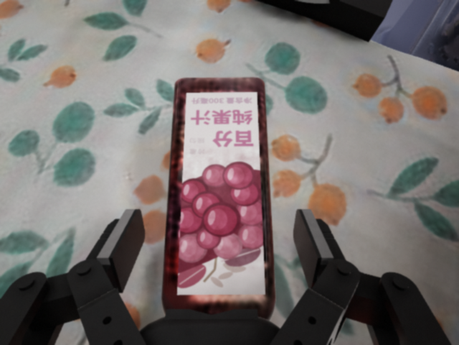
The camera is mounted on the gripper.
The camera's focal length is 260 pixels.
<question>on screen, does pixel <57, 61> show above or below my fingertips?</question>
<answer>Above.</answer>
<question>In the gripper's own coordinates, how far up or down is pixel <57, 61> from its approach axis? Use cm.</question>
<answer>Up 7.3 centimeters.</answer>
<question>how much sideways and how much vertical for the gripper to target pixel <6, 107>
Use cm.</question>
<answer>Left 17.7 centimeters and up 4.1 centimeters.</answer>
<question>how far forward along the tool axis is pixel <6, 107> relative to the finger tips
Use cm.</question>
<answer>Roughly 9.1 centimeters.</answer>
